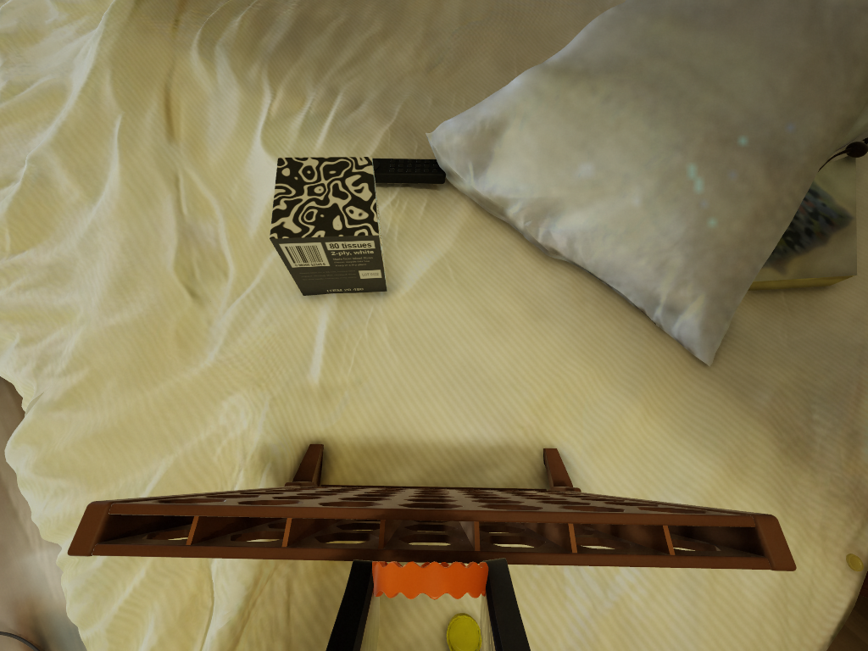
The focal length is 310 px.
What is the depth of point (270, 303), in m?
0.403
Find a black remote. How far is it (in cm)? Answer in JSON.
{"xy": [383, 167], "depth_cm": 48.2}
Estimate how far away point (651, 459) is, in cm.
33.9
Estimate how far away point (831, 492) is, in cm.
31.3
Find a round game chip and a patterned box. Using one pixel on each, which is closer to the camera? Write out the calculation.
Round game chip: at (400, 580), depth ≈ 7.2 cm
Patterned box: at (313, 246), depth ≈ 33.7 cm
Comparison: 7.2 < 33.7
Closer: round game chip
